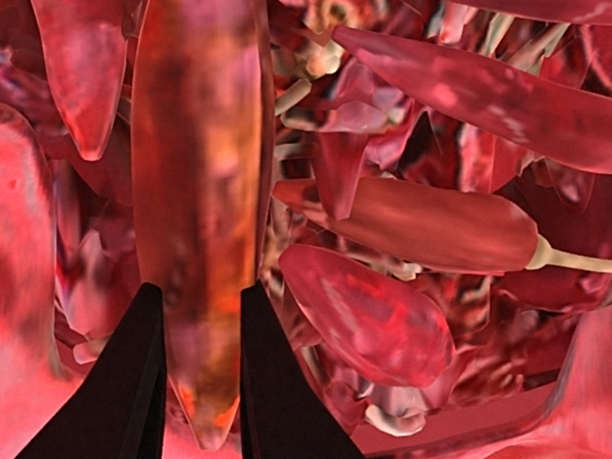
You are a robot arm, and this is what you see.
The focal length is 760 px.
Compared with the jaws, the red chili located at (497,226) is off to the right.
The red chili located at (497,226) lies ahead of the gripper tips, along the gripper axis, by six centimetres.
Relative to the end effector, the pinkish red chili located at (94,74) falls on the left.
